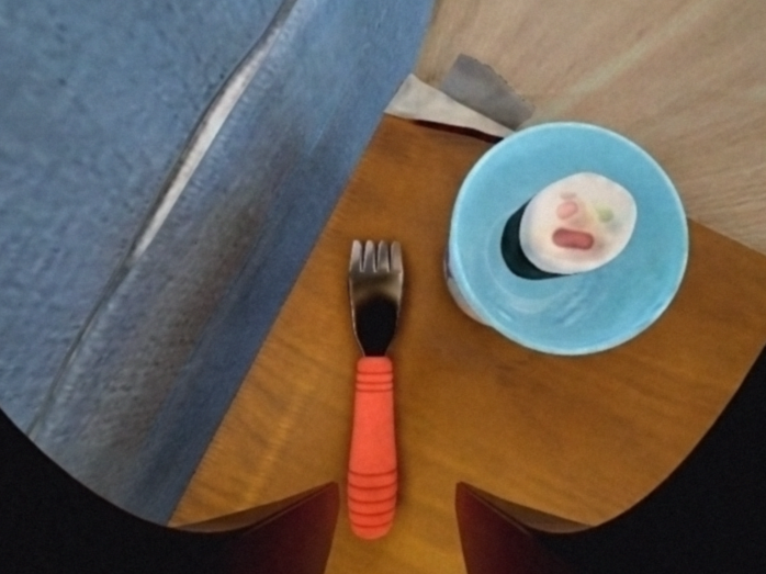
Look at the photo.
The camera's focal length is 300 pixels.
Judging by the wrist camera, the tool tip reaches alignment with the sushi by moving up.
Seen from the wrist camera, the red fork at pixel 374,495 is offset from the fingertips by 0.4in left.
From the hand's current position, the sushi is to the right.
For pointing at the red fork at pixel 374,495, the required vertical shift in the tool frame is down.
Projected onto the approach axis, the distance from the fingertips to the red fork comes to 0.7in.
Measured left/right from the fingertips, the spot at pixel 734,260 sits 7.0in right.
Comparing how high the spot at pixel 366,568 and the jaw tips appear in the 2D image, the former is lower.
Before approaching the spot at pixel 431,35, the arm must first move 0.6in right and 6.8in up.
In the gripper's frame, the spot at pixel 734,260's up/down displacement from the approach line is 2.8in up.
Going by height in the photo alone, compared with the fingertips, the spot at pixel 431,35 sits higher.
